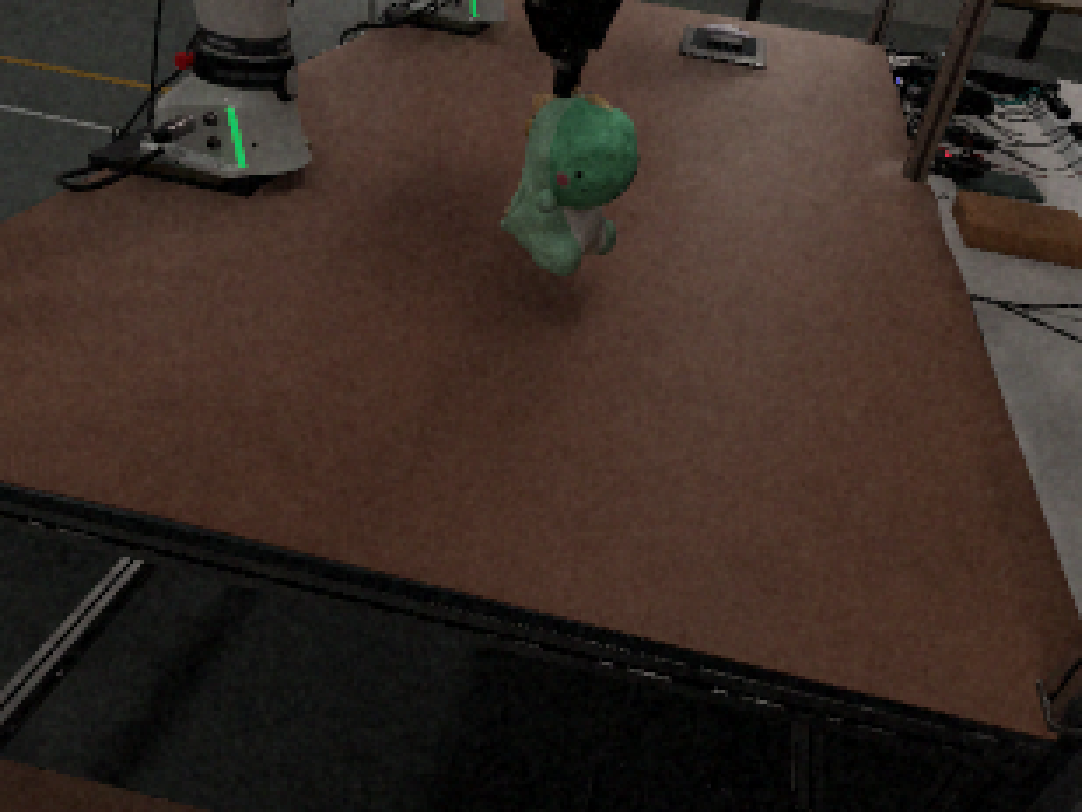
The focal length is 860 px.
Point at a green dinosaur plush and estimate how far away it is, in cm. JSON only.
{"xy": [590, 176], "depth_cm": 88.3}
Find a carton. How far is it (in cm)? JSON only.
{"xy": [1031, 225], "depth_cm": 136.9}
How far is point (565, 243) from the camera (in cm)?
95.0
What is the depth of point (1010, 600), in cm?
74.1
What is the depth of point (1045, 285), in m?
1.291
